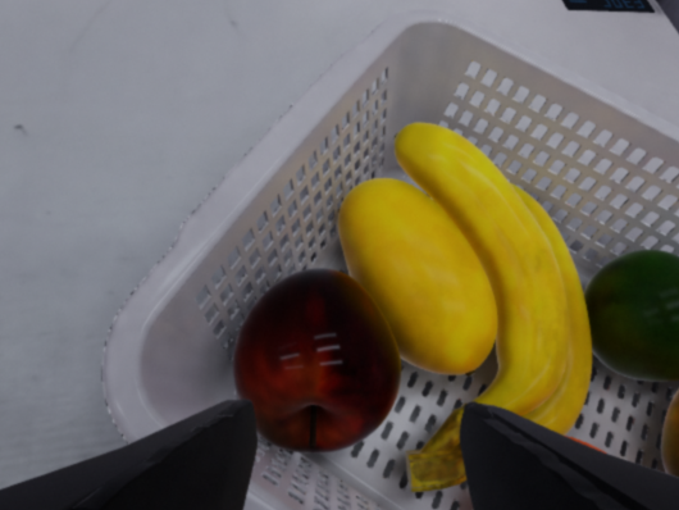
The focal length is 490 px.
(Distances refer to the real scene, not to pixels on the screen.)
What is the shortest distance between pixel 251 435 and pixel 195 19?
0.380 meters

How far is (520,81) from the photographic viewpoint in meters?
0.274

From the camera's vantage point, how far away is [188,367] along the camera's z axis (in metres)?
0.204

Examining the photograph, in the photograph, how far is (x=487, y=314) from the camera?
23.9 cm

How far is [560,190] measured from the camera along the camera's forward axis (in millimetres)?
371

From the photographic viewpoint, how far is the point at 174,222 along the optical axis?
309 millimetres

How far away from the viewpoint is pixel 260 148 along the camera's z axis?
211 mm

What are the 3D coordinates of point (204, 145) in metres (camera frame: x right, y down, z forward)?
(-0.092, -0.075, 0.339)

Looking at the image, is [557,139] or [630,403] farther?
[557,139]

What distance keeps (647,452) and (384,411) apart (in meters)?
0.179

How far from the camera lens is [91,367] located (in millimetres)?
264

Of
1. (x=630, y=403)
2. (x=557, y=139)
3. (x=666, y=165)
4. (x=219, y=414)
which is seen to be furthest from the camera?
(x=557, y=139)

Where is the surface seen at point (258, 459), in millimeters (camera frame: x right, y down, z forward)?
(-31, 77, 189)

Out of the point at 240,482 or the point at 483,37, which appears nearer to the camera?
the point at 240,482

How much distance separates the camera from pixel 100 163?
1.051ft

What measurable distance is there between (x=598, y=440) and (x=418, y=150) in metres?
0.195

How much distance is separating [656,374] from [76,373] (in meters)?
0.309
